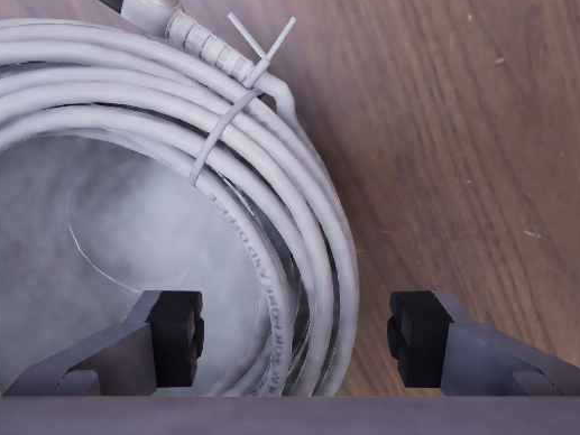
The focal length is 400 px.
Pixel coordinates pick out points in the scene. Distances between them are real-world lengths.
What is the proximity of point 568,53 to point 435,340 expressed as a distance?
15.0cm

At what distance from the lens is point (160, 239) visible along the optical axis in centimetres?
18.2

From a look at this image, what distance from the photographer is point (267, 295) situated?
0.096 meters

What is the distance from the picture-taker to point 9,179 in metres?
0.155

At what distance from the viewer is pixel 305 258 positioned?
100 millimetres

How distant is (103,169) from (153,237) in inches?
1.44

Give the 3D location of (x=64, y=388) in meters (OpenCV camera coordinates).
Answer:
(-0.038, 0.029, 0.067)

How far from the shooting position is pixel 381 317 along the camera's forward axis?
0.207 metres

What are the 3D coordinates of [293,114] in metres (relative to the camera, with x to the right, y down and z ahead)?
(0.001, -0.028, 0.106)

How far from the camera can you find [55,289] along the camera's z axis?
176 mm

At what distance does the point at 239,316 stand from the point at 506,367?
10.7 cm

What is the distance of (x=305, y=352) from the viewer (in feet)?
0.384

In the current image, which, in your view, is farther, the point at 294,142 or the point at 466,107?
the point at 466,107

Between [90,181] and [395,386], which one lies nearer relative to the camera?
[90,181]

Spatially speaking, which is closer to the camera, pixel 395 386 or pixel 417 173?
pixel 417 173

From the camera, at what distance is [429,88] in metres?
0.171

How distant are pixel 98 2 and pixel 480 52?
0.160m
